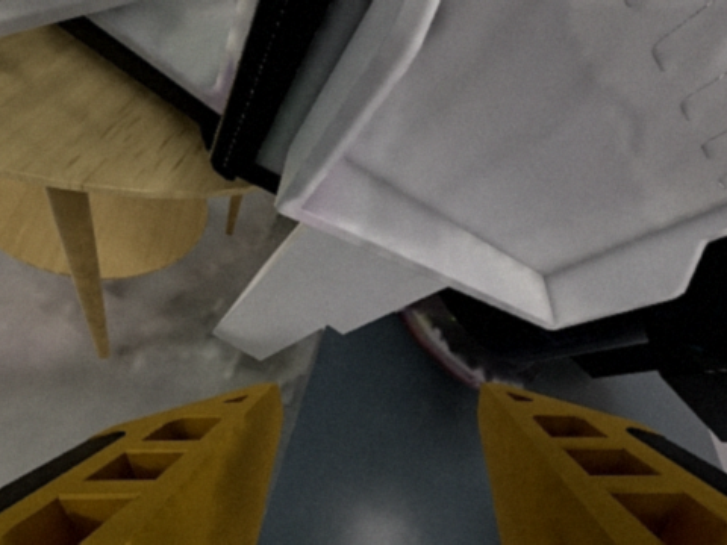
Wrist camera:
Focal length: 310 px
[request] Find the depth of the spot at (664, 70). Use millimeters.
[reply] 156 mm
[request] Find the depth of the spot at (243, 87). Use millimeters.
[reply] 196 mm
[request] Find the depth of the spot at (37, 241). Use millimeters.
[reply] 562 mm
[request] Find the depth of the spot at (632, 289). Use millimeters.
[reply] 268 mm
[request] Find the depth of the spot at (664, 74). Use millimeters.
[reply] 159 mm
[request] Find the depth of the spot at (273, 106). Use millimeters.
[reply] 195 mm
